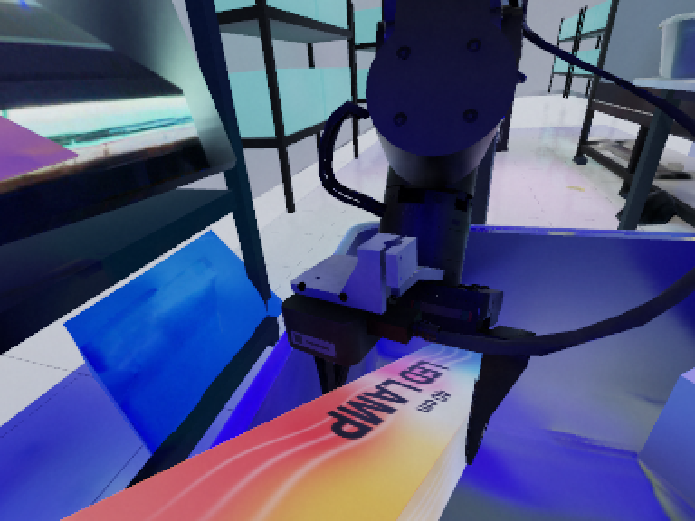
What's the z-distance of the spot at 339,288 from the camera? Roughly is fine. The spot at 339,288 sits about 16 centimeters away.
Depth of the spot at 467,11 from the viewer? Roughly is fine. It's about 13 centimeters away.
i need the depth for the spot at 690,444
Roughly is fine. The depth is 29 centimeters.
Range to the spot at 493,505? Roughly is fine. I'd estimate 30 centimeters.
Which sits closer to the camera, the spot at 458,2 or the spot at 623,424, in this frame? The spot at 458,2 is nearer the lens.
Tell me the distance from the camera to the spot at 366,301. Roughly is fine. Around 15 centimeters.
